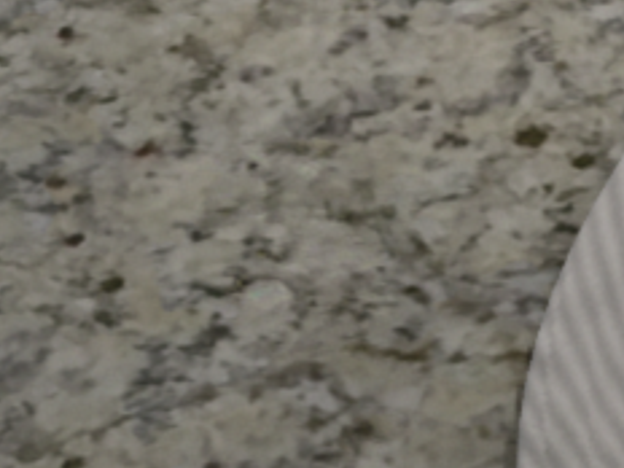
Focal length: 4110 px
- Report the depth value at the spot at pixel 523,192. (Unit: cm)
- Roughly 93.8 centimeters from the viewpoint.
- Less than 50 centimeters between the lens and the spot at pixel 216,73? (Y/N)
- N
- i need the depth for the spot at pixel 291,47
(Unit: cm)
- 98.0 centimeters.
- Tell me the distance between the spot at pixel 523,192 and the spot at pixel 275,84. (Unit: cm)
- Looks like 7.1 centimeters.
